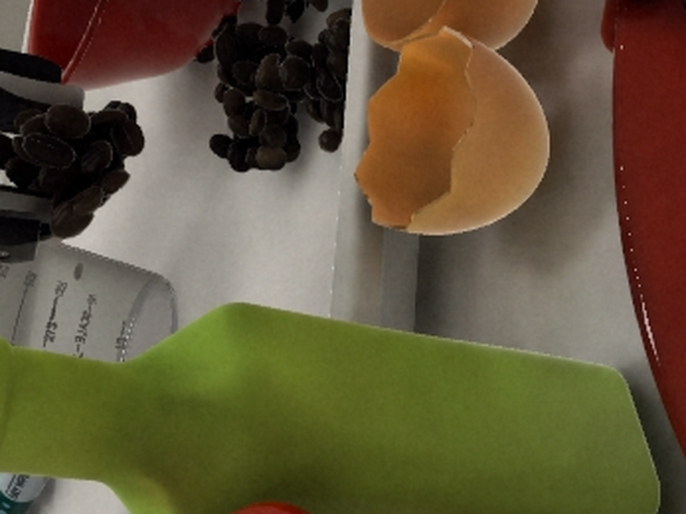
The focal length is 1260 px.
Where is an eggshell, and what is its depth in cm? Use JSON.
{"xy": [463, 125], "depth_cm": 29.2}
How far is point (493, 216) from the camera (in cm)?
26.7
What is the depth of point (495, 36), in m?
0.284
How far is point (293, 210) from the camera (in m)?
0.390
